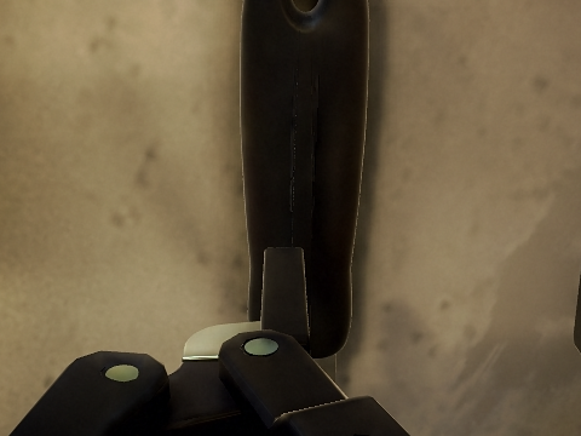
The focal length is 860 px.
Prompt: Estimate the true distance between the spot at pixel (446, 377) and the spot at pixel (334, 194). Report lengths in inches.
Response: approximately 2.9 inches

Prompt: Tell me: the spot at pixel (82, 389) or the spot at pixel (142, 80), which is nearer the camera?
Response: the spot at pixel (82, 389)

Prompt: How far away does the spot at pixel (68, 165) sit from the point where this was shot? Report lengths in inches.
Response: approximately 9.1 inches

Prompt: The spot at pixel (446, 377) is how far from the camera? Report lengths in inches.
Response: approximately 9.9 inches

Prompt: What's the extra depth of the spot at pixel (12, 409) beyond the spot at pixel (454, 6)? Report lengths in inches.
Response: approximately 1.6 inches

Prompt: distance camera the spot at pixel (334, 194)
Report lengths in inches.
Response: approximately 8.5 inches

